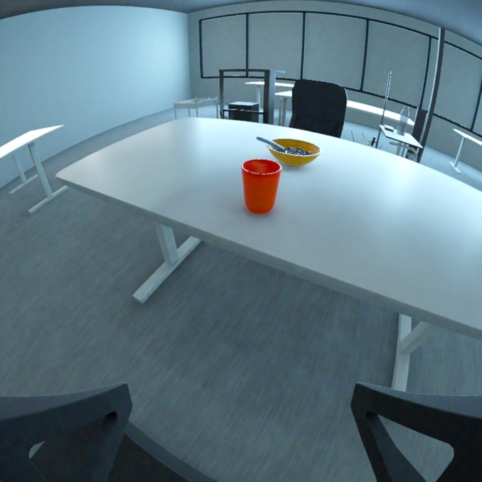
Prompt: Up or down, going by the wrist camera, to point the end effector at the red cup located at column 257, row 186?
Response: I'd say up.

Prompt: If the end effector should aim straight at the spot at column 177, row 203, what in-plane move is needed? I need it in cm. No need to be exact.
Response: The offset is 13 centimetres to the left and 14 centimetres up.

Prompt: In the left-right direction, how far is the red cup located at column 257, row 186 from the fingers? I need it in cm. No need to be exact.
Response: About 3 centimetres to the right, I think.

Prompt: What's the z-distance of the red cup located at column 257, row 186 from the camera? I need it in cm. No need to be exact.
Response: About 38 centimetres from the camera.

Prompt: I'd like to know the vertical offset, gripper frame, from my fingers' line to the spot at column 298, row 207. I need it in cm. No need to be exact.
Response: Jog 13 centimetres up.

